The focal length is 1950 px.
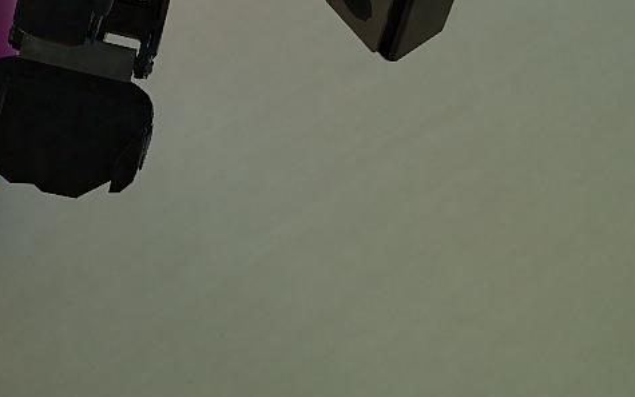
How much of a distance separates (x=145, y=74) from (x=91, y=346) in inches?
8.64

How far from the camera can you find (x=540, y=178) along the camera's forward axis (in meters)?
0.919

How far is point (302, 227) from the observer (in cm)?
88.7

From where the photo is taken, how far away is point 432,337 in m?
0.873

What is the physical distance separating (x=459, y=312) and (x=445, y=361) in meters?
0.025

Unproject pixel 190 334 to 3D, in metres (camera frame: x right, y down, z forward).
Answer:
(-0.056, 0.060, 0.854)

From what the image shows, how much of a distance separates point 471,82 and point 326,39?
72 mm

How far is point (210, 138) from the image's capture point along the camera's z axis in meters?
0.901

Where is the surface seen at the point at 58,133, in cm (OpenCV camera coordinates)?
(-8.6, -2.2, 63.9)

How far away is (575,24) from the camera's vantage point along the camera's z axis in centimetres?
96.3

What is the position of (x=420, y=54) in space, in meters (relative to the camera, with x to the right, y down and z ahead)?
(0.049, -0.070, 0.941)

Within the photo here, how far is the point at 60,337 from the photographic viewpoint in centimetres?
84.4

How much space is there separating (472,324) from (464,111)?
11.0 cm

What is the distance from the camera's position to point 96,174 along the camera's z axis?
25.13 inches

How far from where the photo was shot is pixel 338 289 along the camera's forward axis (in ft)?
2.875

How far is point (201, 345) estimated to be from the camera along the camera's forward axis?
2.799 ft
